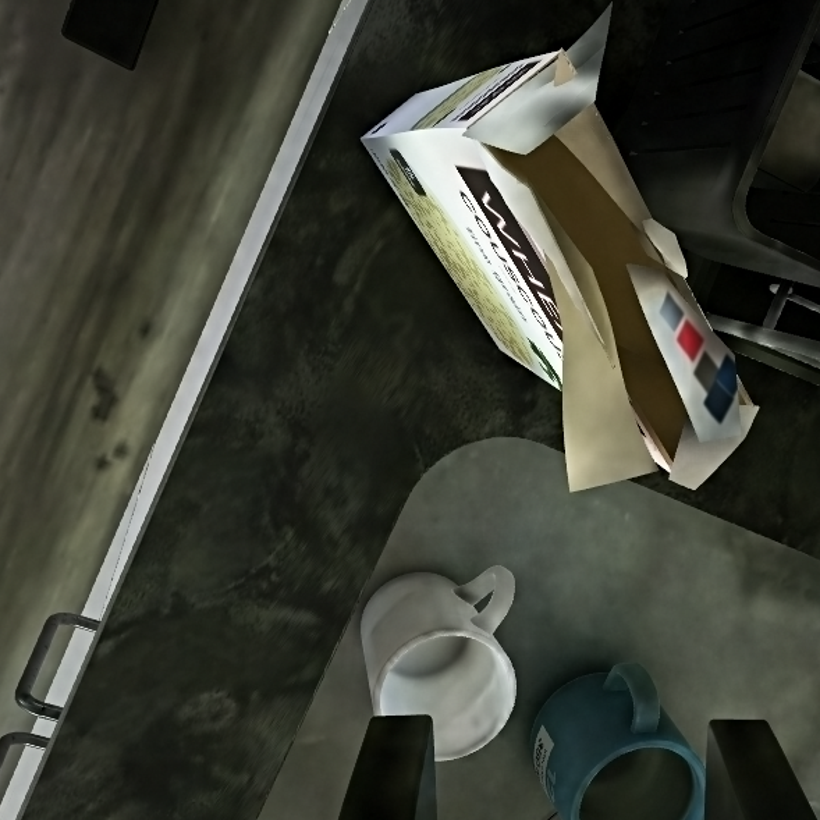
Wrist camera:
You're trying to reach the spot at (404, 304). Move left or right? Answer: left
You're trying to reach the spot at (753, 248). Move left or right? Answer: right
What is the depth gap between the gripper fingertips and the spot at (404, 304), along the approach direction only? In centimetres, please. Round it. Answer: 27
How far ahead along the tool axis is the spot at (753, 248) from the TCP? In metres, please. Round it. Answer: 0.15
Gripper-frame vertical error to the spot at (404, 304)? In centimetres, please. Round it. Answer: up 5
